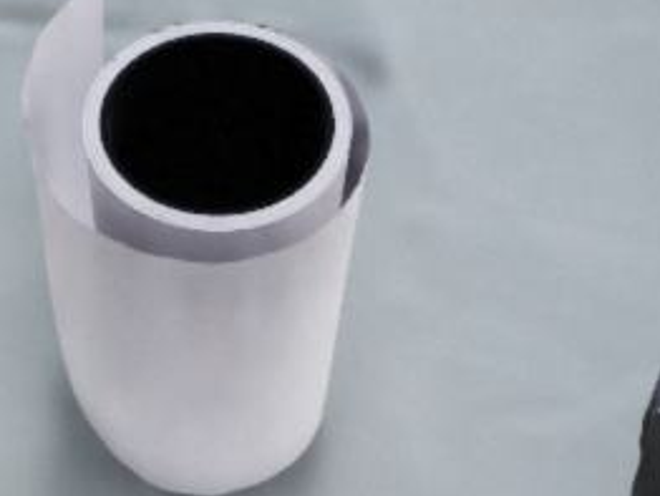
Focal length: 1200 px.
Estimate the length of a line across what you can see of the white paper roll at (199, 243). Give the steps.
Real span ≈ 3.3 cm
Opposite edges: (40, 215), (347, 270)
Apparent span = √((347 − 40)² + (270 − 215)²) = 312 px
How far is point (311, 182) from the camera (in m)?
0.118
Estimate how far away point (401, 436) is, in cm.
16.2
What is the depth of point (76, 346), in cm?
14.0
